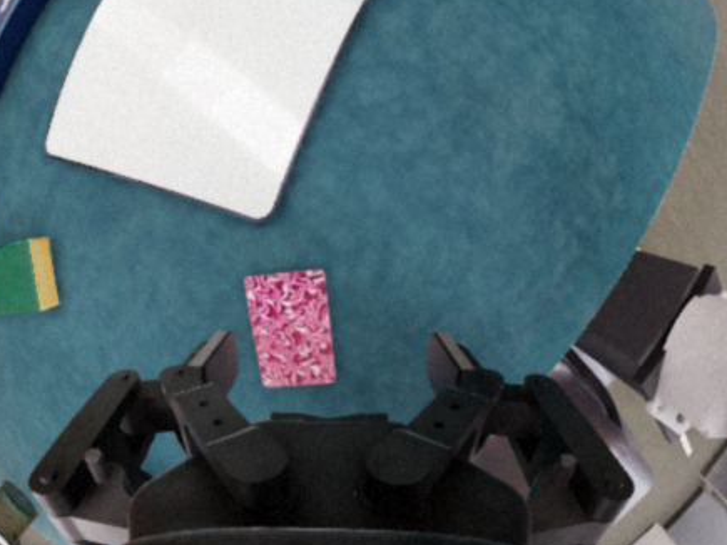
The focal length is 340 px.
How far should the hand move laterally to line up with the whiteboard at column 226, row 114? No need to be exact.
7 centimetres to the left.
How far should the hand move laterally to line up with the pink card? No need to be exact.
3 centimetres to the left.
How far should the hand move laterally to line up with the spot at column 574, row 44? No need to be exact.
20 centimetres to the right.
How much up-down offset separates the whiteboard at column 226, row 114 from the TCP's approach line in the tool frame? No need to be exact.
13 centimetres up.
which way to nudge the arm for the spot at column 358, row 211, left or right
Right.
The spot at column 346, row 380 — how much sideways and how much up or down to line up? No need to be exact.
1 centimetre to the right, then 7 centimetres down.
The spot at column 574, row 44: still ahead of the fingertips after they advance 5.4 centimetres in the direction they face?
Yes.
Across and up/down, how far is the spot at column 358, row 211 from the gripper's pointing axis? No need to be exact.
Shift 2 centimetres to the right and 6 centimetres up.
